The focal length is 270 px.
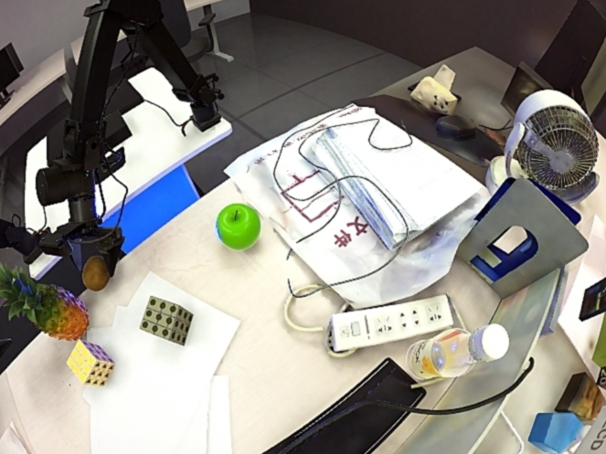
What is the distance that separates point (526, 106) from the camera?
1.271 ft

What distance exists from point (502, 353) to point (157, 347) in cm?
48.4

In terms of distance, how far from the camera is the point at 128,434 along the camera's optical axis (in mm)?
296

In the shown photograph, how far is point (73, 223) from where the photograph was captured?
36.2cm

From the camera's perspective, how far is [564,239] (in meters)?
0.25

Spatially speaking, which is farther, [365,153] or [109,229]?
[365,153]

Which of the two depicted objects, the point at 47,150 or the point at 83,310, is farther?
the point at 47,150

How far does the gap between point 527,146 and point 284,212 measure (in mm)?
499

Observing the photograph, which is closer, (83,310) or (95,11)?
(95,11)

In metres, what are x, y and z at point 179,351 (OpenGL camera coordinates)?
(-0.201, -0.204, -0.384)

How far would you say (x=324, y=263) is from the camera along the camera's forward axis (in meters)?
0.44

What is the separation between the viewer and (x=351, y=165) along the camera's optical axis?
50.3 centimetres

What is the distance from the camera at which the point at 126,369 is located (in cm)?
35.8

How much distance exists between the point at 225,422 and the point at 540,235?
53.9 cm

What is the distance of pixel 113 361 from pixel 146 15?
0.60 m

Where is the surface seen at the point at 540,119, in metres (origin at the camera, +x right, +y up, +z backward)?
(0.446, 0.199, -0.345)

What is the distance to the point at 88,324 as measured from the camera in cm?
38.5
